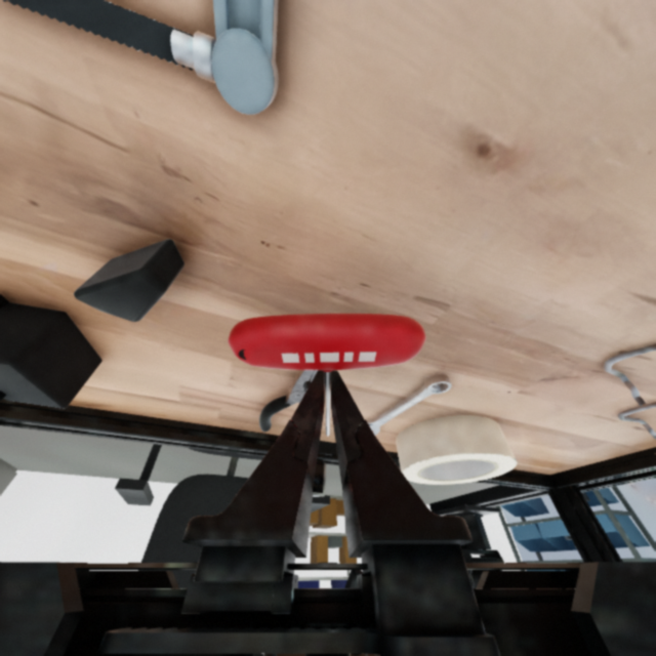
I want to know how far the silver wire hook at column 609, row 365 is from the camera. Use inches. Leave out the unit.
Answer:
7.5
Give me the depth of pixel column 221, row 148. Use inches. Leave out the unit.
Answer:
3.7
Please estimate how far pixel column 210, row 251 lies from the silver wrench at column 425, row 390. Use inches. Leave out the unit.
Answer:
7.4
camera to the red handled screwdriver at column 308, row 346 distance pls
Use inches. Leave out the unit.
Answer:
3.8
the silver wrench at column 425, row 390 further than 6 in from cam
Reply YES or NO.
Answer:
YES
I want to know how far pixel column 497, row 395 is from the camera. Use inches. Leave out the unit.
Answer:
9.1
